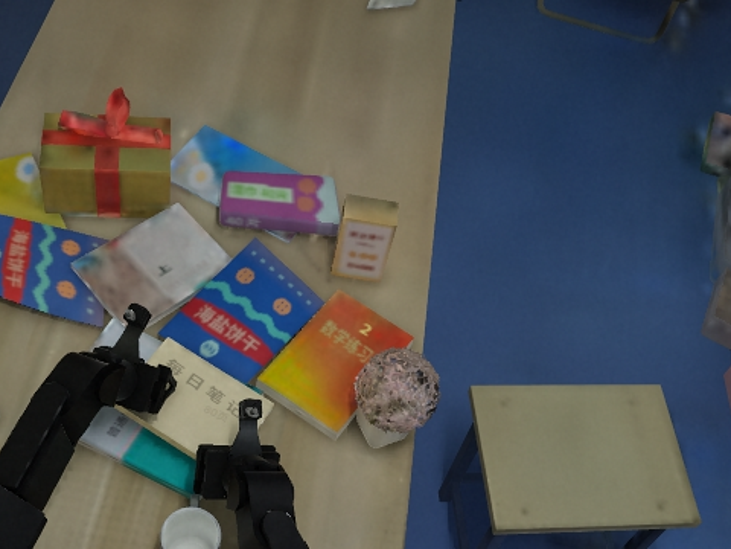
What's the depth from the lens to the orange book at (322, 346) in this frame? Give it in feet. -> 5.5 ft
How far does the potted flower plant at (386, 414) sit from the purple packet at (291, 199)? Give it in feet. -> 1.6 ft
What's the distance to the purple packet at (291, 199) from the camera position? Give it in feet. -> 5.9 ft
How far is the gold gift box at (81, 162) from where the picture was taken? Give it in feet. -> 5.5 ft
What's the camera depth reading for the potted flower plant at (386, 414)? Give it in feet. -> 4.9 ft
